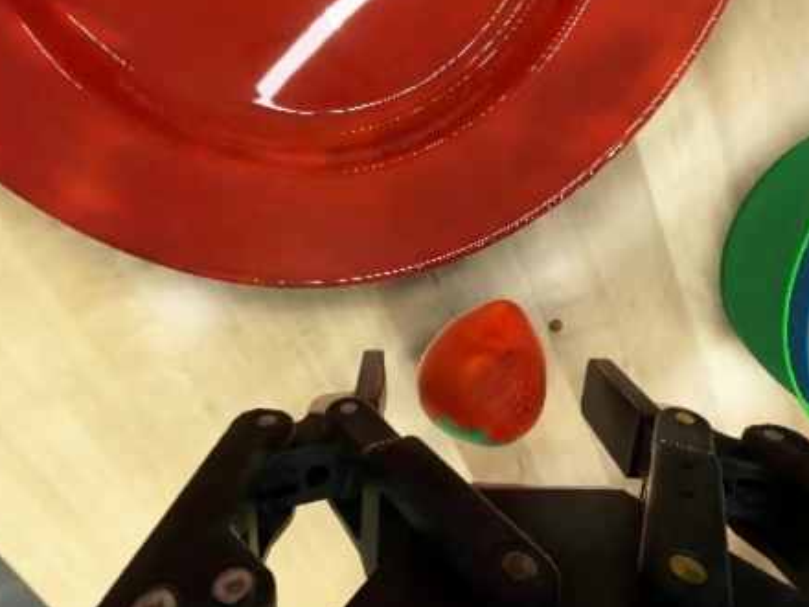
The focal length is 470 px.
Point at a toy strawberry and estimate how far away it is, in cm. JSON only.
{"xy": [464, 396], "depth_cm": 14.2}
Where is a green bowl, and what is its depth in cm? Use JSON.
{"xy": [762, 234], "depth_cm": 14.7}
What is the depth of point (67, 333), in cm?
17.5
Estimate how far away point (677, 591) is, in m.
0.064
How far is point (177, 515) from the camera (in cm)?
7.8
